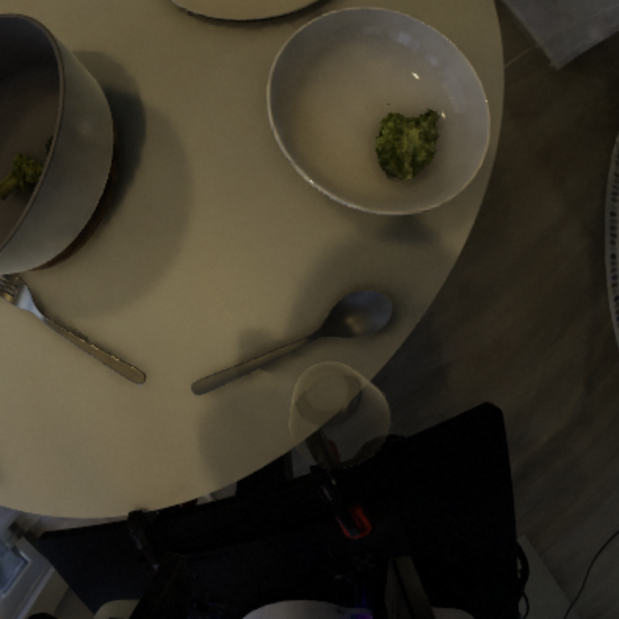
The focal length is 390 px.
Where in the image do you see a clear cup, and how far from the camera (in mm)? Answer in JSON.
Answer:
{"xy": [342, 427], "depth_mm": 330}

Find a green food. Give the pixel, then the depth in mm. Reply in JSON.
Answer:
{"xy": [397, 133], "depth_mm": 276}

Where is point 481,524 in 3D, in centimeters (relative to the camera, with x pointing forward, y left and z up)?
(39.8, -21.3, -26.8)

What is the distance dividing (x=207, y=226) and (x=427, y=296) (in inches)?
7.92

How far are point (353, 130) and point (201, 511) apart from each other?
0.401 meters

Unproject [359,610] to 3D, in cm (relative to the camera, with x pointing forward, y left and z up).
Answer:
(35.3, -5.8, -34.9)

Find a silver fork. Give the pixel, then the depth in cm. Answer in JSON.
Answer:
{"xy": [27, 300], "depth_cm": 30.0}

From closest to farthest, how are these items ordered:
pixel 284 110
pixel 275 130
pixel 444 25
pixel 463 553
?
pixel 275 130
pixel 284 110
pixel 444 25
pixel 463 553

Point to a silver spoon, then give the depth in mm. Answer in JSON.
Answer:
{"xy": [347, 315], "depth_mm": 331}

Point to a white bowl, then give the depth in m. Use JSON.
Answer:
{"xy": [340, 121], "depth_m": 0.300}

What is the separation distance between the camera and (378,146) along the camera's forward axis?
284 mm

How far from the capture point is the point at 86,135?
0.212 metres

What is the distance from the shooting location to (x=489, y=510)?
39.6 cm

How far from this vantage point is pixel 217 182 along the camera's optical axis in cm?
30.7

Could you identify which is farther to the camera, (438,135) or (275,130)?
(438,135)

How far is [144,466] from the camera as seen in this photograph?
336 mm

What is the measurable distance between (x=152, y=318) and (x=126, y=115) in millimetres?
186

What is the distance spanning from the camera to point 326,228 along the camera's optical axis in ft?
1.052

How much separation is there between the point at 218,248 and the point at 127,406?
0.170 meters

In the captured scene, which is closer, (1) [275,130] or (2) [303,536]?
(1) [275,130]

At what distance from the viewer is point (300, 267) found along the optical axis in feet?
1.061

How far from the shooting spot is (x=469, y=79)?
10.48 inches
